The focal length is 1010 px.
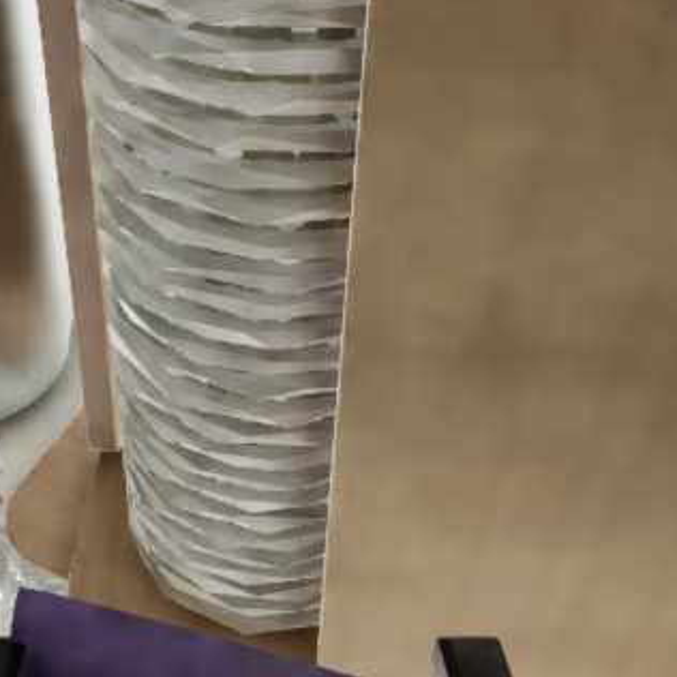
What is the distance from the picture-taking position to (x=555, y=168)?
14.2cm

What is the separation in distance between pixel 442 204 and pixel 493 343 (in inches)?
1.14

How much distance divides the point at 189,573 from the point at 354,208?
12.3 centimetres

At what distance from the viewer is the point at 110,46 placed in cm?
15.5

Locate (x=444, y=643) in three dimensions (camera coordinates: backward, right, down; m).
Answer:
(-0.111, 0.011, 0.033)

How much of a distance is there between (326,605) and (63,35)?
131 millimetres

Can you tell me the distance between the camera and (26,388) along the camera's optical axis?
0.33 m

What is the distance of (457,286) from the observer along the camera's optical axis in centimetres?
15.7

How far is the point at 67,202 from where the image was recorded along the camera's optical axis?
0.730 ft

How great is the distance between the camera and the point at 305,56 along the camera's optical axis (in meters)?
0.14

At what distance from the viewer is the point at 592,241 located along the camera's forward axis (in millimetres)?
150

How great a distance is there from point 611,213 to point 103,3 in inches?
3.21

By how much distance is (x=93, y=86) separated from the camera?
0.563 ft

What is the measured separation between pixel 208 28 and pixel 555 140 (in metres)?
0.05

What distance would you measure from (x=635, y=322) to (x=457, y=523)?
0.06 meters

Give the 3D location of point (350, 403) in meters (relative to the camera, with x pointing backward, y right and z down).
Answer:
(-0.175, 0.002, 0.011)

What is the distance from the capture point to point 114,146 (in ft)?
0.56

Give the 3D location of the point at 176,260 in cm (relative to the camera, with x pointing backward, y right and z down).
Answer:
(-17.1, -2.8, -1.3)
